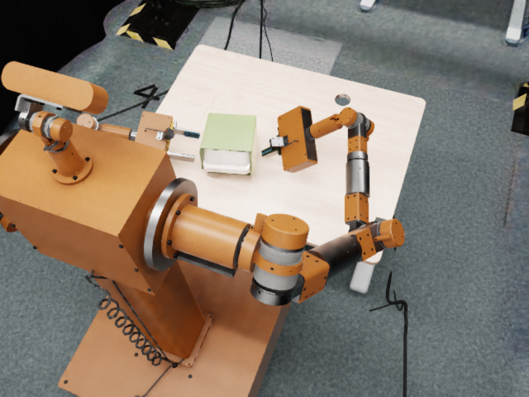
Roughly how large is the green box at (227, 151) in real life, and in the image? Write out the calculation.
Physical size: about 17.2 cm
Edge pixels: (226, 173), (231, 114)
Size in the image = sqrt((231 - 226)^2 + (173 - 114)^2) = 59 px
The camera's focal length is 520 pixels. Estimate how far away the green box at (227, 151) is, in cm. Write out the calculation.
Distance = focal length * physical size / size in the image = 520 * 17.2 / 59 = 151.6 cm
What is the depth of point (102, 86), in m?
2.589
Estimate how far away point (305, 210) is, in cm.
146.8
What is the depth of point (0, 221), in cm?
136.7
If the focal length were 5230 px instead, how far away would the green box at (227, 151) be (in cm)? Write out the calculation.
Distance = focal length * physical size / size in the image = 5230 * 17.2 / 59 = 1524.7 cm
